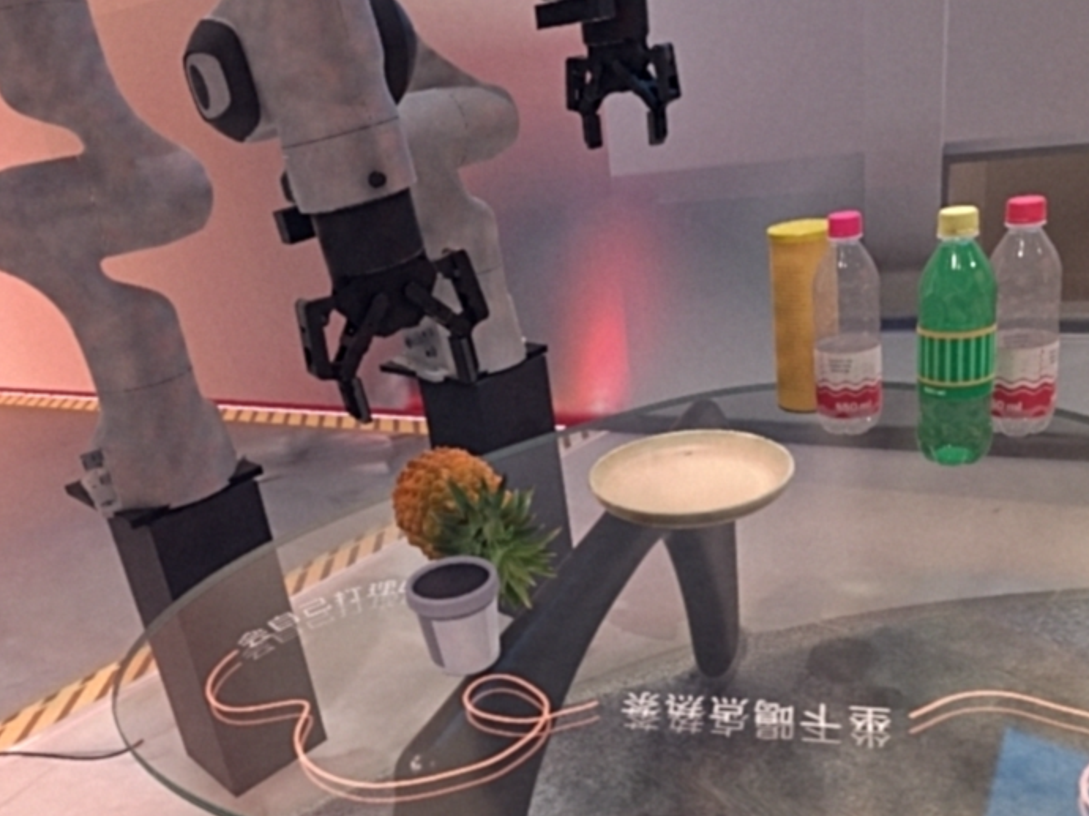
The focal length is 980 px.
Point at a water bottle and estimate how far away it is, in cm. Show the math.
Position in the image: (837, 376)
Opposite edges: (844, 211), (847, 434)
Size in the image = sqrt((847 - 844)**2 + (434 - 211)**2) = 223 px
Physical size ~ 22.3 cm
Distance = focal length * physical size / size in the image = 980 * 22.3 / 223 = 98.0 cm
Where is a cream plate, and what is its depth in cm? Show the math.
Position in the image: (699, 466)
Opposite edges: (589, 479), (791, 479)
Size in the image = 791 - 589 = 202 px
Physical size ~ 19.5 cm
Distance = focal length * physical size / size in the image = 980 * 19.5 / 202 = 94.6 cm
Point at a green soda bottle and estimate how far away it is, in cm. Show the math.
Position in the image: (947, 419)
Opposite edges: (955, 466), (958, 206)
Size in the image = sqrt((958 - 955)**2 + (466 - 206)**2) = 260 px
Physical size ~ 23.2 cm
Distance = focal length * physical size / size in the image = 980 * 23.2 / 260 = 87.4 cm
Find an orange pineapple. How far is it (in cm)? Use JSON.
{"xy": [456, 516], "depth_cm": 79.5}
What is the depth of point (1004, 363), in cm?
91.8
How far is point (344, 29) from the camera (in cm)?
63.6
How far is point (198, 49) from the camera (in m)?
0.69
